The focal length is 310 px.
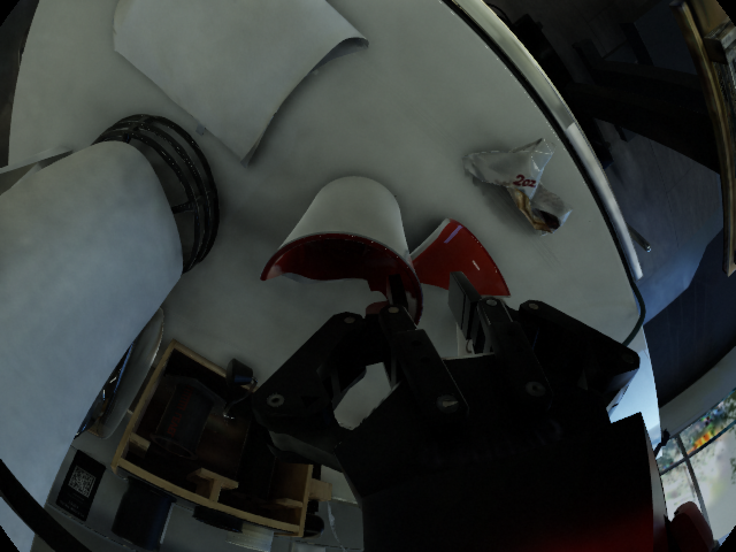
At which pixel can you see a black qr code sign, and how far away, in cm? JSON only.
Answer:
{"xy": [83, 466], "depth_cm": 23.9}

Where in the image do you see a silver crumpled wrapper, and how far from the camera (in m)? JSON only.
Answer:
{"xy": [522, 178], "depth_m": 0.181}

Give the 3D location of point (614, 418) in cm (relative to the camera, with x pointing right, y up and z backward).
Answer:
(57.7, -33.2, -49.8)

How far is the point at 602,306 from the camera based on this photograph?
0.30m

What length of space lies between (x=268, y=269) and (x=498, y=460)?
132mm

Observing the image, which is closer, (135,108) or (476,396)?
(476,396)

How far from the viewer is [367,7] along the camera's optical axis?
0.15 metres

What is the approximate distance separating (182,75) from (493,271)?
302 millimetres

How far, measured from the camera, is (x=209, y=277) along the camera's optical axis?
0.963 ft

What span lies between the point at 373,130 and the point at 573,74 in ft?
3.72

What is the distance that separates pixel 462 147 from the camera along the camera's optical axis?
0.686ft

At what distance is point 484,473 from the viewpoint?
4.0cm

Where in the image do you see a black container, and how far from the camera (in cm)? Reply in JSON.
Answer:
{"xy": [154, 512], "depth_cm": 21.8}

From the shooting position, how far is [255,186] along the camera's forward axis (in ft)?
0.77

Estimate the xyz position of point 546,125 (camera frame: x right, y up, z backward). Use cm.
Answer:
(13.9, 11.7, -19.0)

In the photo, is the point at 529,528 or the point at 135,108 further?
the point at 135,108

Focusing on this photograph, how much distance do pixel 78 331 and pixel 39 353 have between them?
0.03 meters

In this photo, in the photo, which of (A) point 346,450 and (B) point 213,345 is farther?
(B) point 213,345

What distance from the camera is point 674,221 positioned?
1050mm

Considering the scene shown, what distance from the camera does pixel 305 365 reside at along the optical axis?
0.09 metres
